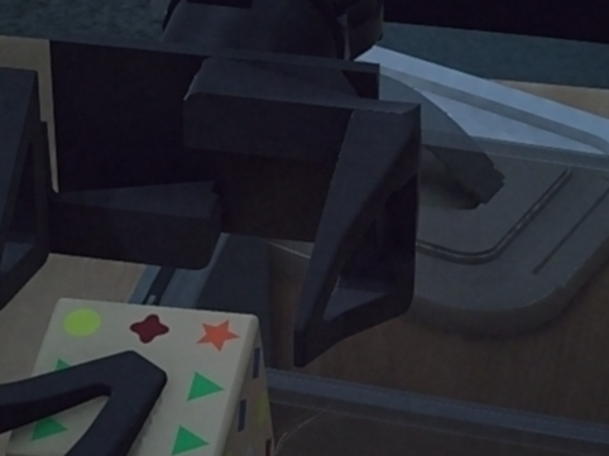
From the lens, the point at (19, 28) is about 2.5 m away.
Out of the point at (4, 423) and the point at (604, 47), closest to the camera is the point at (4, 423).
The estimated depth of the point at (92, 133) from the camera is 0.8 m.
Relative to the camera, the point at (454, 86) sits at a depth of 1.2 m.
